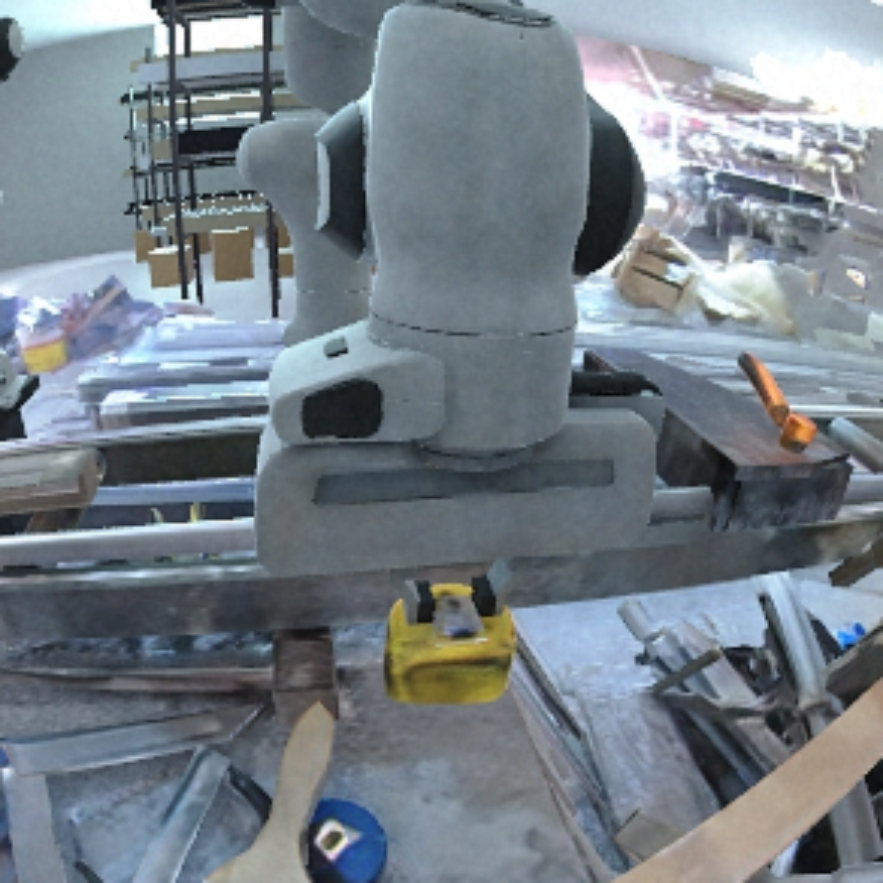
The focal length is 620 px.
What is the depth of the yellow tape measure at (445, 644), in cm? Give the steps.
True span ~ 6.8 cm
Endpoints: (384, 644), (514, 644)
Apparent span = 514 - 384 = 130 px
Depth = focal length * true span / apparent span = 620 * 6.8 / 130 = 32.4 cm
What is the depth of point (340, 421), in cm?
23.6
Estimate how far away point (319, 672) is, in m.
0.391
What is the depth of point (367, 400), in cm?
23.1
